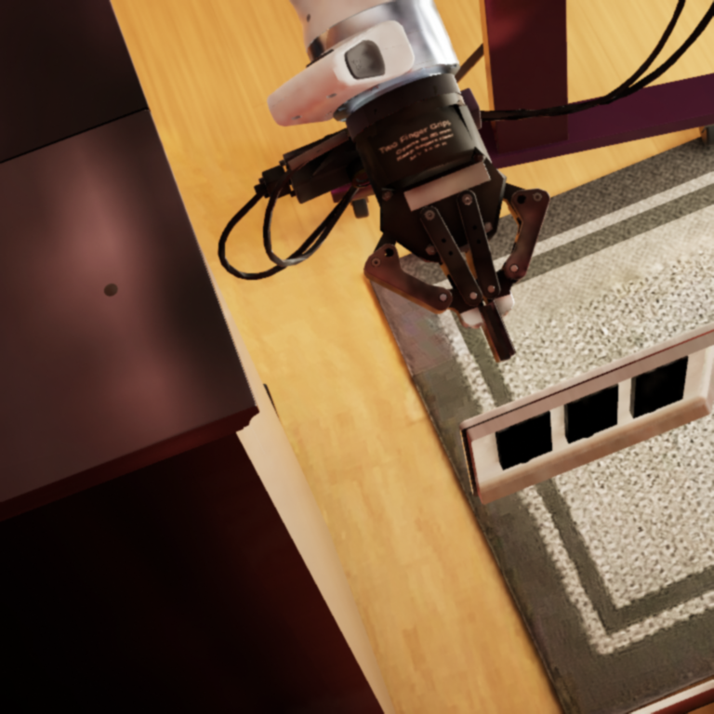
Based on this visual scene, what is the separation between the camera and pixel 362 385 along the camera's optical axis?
2.33 meters

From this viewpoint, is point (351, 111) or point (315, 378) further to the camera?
point (315, 378)

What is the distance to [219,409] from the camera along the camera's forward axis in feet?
2.98

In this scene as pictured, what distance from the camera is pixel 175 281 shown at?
0.95 m

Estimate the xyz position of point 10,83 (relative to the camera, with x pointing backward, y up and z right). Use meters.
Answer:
(-1.022, 0.175, -0.221)

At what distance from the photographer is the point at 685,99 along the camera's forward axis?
7.515ft

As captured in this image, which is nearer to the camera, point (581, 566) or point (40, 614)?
point (40, 614)

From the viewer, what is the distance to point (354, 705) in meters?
1.58

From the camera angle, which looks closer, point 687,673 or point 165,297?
point 165,297

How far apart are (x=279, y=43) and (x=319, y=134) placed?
0.19m

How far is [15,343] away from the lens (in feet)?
3.10

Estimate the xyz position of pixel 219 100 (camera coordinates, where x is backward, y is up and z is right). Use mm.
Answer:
(-2570, 411, -220)

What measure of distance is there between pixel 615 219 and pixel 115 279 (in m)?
1.53

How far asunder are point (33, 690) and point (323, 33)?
56.2 centimetres

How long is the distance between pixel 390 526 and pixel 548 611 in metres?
0.25

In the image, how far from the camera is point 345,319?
2.38 m

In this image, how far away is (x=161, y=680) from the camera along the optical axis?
131.8 centimetres
